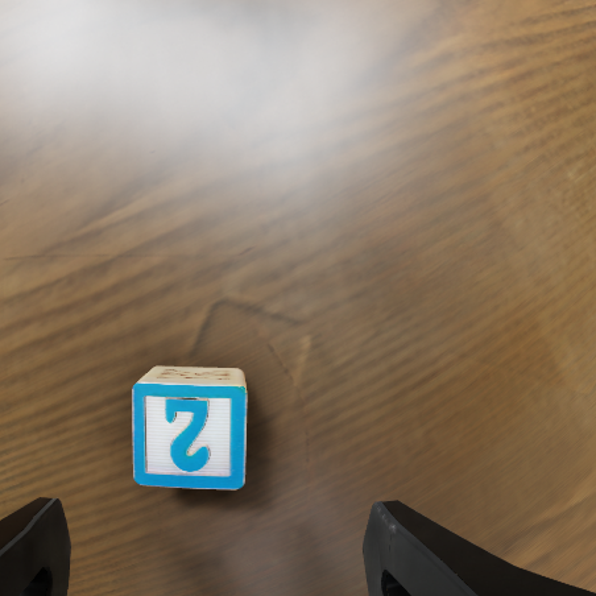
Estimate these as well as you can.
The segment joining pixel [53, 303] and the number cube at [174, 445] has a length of 0.065 m.
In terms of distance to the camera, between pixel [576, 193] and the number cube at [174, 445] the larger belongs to pixel [576, 193].
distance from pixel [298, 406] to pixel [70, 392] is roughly 0.075 m
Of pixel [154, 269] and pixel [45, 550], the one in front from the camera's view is pixel [45, 550].
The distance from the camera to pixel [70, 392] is 0.146 m.
